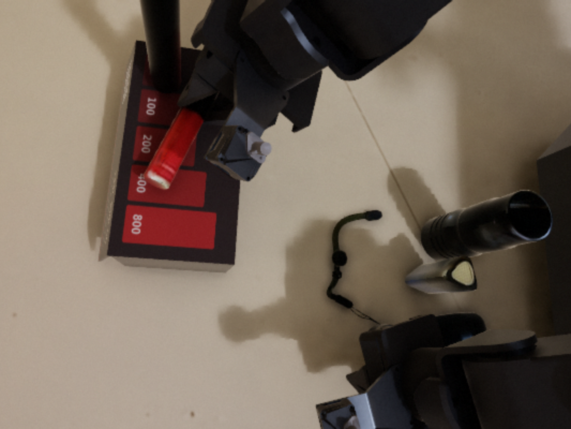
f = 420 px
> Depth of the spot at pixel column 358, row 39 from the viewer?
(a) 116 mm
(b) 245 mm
(b)
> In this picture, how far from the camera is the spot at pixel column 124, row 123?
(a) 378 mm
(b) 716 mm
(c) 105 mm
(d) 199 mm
(a)
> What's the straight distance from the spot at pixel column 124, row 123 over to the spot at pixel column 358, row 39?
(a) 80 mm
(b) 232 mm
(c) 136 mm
(b)
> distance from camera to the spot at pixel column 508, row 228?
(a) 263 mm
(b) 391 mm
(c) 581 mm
(b)
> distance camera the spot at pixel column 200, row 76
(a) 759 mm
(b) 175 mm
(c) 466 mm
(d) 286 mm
(d)
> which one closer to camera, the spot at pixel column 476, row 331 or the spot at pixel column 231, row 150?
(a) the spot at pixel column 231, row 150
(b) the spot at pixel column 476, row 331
(a)
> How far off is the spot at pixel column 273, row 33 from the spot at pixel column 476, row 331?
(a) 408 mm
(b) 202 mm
(a)
